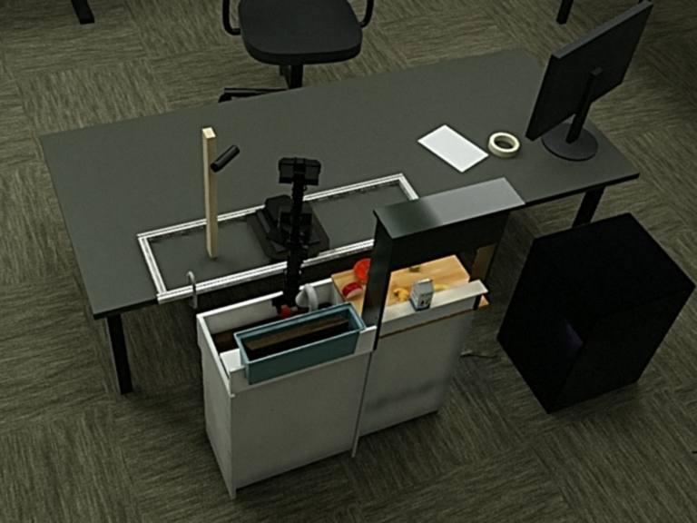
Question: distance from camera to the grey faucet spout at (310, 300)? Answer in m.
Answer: around 2.05 metres

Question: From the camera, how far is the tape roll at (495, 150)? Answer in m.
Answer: around 2.84 metres

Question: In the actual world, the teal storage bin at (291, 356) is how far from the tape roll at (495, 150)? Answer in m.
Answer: around 1.21 metres

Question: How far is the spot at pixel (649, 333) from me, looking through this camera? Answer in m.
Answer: around 2.64 metres

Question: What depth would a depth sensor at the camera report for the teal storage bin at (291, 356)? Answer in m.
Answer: around 2.01 metres

